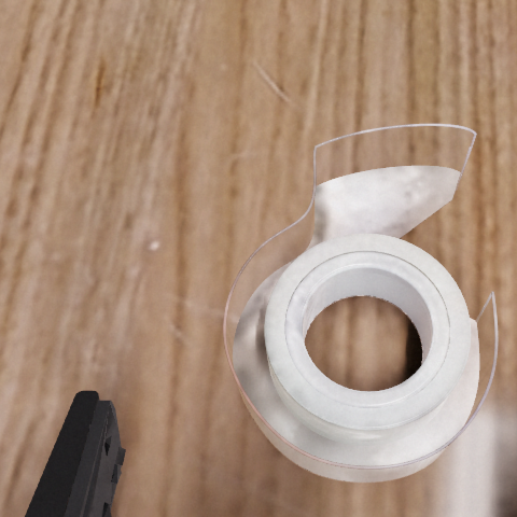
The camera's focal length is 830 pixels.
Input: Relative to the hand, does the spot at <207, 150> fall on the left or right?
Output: left
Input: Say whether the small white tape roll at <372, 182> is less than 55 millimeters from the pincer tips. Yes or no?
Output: no
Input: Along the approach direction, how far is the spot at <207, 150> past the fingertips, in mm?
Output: 98 millimeters
